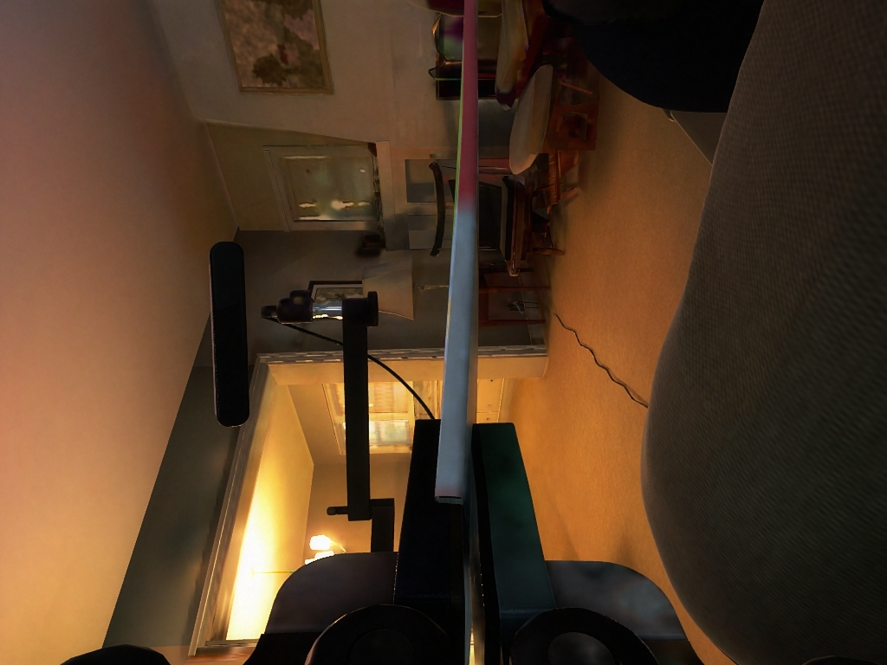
How far off is point (663, 100) from the fingertips in each gripper direction? Use a full sentence.
=> For the jaws to reach point (663, 100), they need to travel 0.147 meters to the right, 0.069 meters up and 0.339 meters forward.
how far left or right do the fingers have to go to be in line with point (777, 446)
Use a full sentence.
=> The lateral shift required before the jaws line up with point (777, 446) is 0.138 meters to the right.
Robot self-check: advance 0.06 meters in gripper direction; still short of point (777, 446)?
=> Yes
How do I get my jaws over to point (713, 12)? Need all three directions. Use a full sentence.
=> To touch point (713, 12), the robot must shift its gripper 0.142 meters to the right, 0.110 meters up and 0.268 meters forward.
